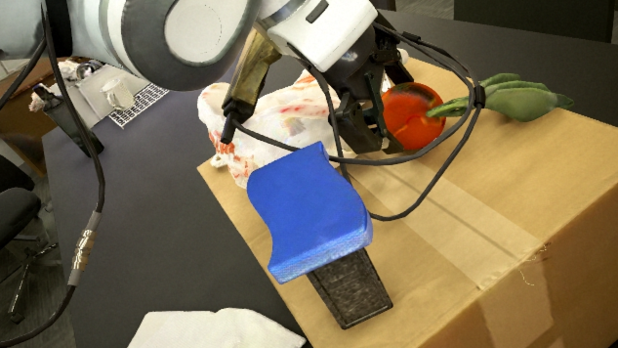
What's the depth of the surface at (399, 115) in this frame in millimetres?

521 millimeters

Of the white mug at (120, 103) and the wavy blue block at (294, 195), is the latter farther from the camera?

no

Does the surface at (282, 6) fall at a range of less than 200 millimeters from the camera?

no

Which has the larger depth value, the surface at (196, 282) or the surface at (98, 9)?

the surface at (196, 282)

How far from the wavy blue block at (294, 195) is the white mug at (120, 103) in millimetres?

1629 millimeters

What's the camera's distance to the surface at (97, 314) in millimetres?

999 millimeters

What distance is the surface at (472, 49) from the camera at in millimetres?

1173 millimeters

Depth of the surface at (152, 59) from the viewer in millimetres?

321 millimeters

